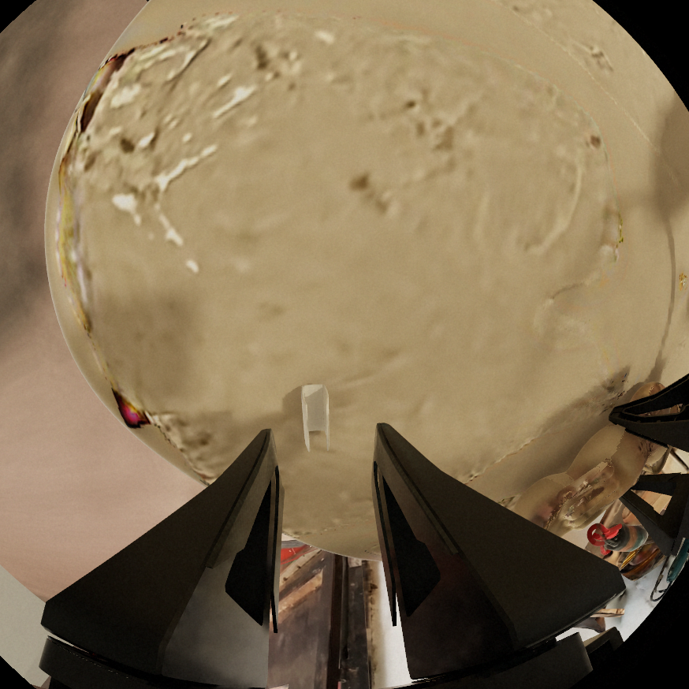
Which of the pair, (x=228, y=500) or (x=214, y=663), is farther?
(x=228, y=500)

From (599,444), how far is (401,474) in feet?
0.595

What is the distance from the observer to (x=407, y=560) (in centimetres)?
7.0

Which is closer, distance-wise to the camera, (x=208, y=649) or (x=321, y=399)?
(x=208, y=649)

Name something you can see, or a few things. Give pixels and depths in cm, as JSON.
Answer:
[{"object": "small off-white channel", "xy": [312, 421], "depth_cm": 13.0}]

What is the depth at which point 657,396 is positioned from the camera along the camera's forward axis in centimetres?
13.3

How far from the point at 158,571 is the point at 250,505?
2.7 cm

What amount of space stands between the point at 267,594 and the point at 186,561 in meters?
0.048

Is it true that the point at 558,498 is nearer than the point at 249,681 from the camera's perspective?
No

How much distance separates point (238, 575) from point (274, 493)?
3.0 cm

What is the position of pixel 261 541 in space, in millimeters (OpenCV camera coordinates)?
(-23, 56, 73)

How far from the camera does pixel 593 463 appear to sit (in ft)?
0.471

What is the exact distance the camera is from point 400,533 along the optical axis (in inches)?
2.98

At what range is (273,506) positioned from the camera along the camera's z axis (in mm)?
84

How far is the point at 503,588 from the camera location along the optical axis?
0.028 meters

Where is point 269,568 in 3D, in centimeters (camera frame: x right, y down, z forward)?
(-2.0, 6.4, 7.0)

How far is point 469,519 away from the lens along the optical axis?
4.5cm

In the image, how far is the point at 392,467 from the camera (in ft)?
0.227
